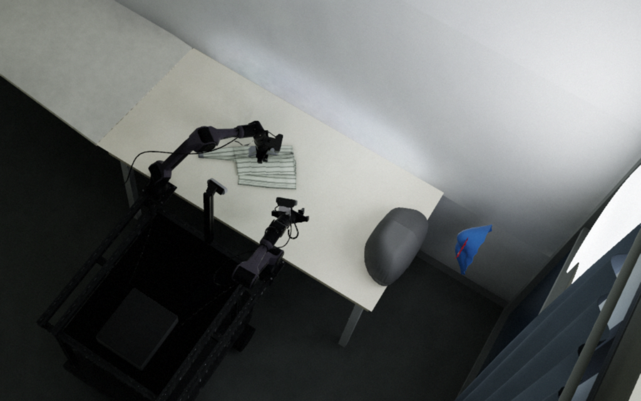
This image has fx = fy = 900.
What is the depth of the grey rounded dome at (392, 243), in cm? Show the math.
Actual span ≈ 37.9 cm
Opposite edges: (371, 277), (416, 209)
Apparent span = √((416 − 371)² + (277 − 209)²) = 82 px
Depth = focal length × actual span / apparent span = 900 × 37.9 / 82 = 416.0 cm
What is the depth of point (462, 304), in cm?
482.3
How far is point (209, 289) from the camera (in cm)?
392.6
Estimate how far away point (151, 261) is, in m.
3.953
